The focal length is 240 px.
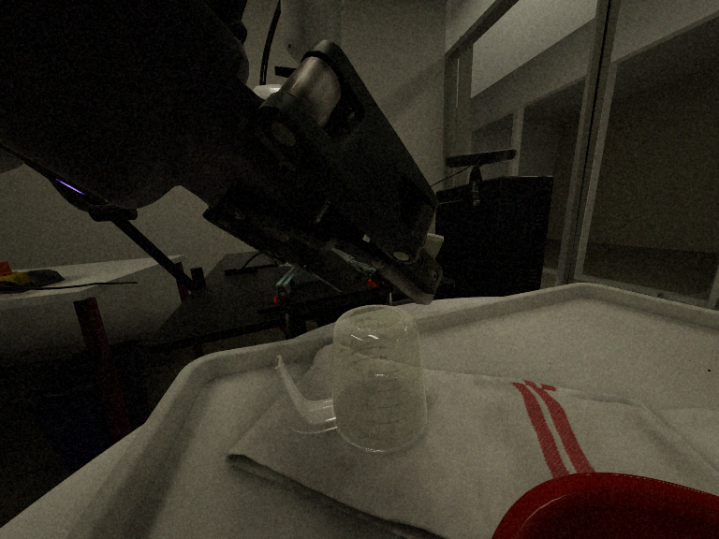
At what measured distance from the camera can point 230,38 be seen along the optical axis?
7.4 cm

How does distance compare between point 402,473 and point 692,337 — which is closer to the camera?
point 402,473

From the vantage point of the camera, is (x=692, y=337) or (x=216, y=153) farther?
(x=692, y=337)

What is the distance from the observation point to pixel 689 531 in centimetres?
9.4

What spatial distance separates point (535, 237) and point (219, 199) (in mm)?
1660

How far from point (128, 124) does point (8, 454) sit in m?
1.92

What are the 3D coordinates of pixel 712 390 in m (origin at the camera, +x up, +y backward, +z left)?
(-0.110, -0.215, -0.319)

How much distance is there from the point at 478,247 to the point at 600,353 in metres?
1.26

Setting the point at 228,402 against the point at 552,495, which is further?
the point at 228,402

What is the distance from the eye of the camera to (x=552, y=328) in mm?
336

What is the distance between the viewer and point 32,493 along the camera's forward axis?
33.77 inches

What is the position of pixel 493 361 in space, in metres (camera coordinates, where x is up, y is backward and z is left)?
(-0.106, -0.274, -0.155)

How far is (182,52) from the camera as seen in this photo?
0.06 metres

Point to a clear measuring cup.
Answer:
(383, 409)

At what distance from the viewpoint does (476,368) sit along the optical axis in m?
0.27

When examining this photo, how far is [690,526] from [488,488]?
7.9 centimetres

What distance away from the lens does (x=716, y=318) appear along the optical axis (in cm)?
30.2

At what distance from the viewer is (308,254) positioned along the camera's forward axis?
0.16 meters
